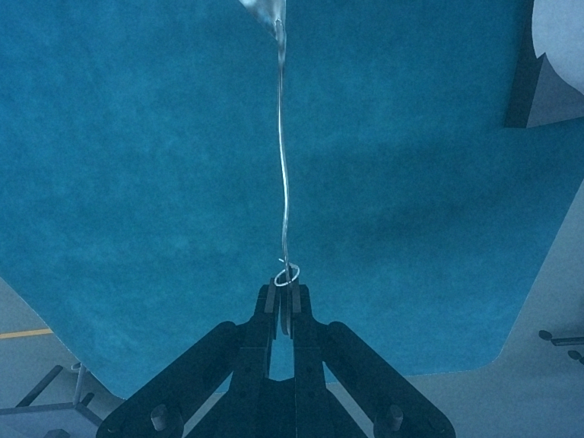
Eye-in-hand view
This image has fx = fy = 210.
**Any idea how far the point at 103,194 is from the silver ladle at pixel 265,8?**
0.257 m

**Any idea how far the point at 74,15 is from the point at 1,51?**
0.073 m

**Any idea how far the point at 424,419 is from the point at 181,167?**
0.240 m

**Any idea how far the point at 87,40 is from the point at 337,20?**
0.195 m

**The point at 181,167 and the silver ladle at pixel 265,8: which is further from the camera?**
the point at 181,167

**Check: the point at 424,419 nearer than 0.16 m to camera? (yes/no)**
yes

